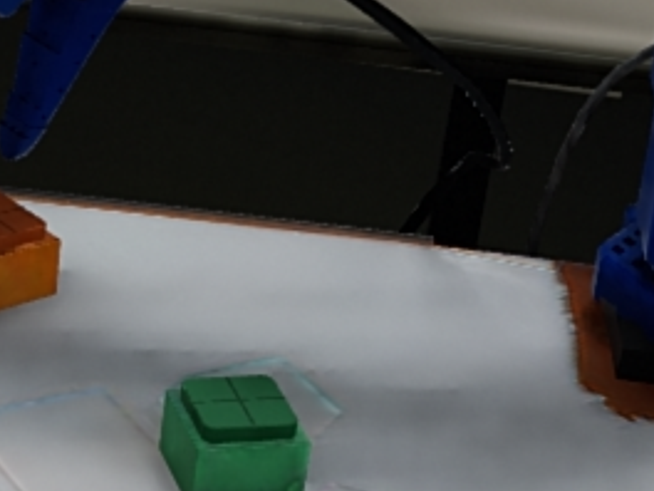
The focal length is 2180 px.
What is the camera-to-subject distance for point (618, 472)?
0.625 metres

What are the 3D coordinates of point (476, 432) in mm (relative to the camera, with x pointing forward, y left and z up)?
(634, -43, -54)

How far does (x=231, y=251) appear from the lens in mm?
719

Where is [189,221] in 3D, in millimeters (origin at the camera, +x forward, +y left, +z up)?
(735, 46, 8)

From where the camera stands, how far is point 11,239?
65.5 cm

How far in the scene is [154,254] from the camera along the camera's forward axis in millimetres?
710

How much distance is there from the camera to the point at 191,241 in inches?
28.42

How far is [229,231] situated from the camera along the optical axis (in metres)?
0.732

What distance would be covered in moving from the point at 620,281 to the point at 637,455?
7.3 cm

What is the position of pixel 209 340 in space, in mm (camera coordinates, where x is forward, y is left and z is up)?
(662, 36, -29)

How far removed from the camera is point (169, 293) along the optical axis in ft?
2.251

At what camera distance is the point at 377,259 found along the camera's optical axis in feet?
2.392

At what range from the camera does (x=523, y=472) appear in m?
0.618
